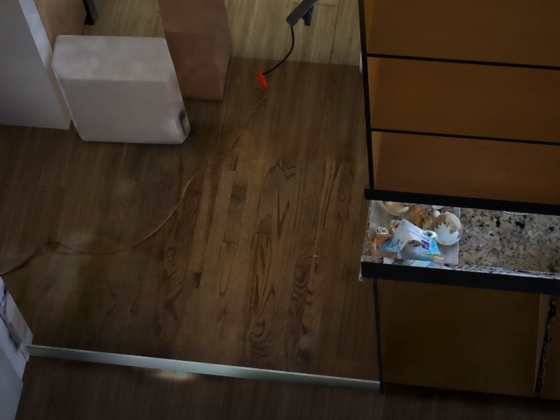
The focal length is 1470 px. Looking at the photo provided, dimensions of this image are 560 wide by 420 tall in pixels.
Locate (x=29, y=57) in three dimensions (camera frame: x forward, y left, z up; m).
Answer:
(5.431, 0.927, 0.563)

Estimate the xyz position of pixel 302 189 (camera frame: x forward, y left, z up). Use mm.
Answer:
(5619, -85, 80)

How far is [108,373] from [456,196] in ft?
6.21

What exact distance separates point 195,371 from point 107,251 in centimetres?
61.9

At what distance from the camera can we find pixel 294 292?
540.6 centimetres

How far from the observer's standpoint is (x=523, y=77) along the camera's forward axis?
369.8cm

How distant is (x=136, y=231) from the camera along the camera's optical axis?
5.59m

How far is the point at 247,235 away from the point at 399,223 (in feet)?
4.27

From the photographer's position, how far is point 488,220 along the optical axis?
445.1 cm

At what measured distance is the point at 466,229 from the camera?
4.44m

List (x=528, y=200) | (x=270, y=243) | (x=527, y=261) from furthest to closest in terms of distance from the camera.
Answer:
(x=270, y=243), (x=527, y=261), (x=528, y=200)

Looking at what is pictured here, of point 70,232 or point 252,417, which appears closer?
point 252,417

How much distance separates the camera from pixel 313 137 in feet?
18.80

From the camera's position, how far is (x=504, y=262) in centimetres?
437.7

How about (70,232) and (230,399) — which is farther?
(70,232)

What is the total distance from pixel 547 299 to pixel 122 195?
184.6 cm

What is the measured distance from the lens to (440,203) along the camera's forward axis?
12.919 ft
